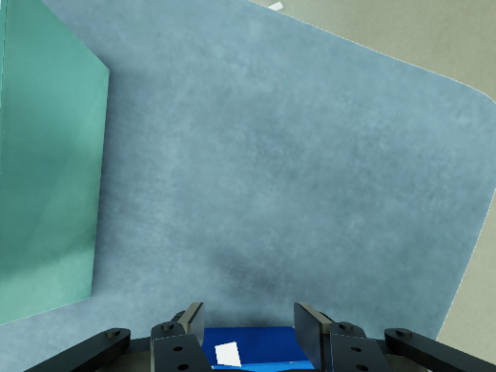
Operator: Do you know how far the fingertips are from the spot at 343,89 (centimeters)?
Robot: 18.1
Operator: Do you know how far the fingertips are from the spot at 155,94 (centimeters)?
Robot: 17.6
Operator: Do you know how far the fingertips are from the spot at 396,120 (centimeters)?
Robot: 18.4
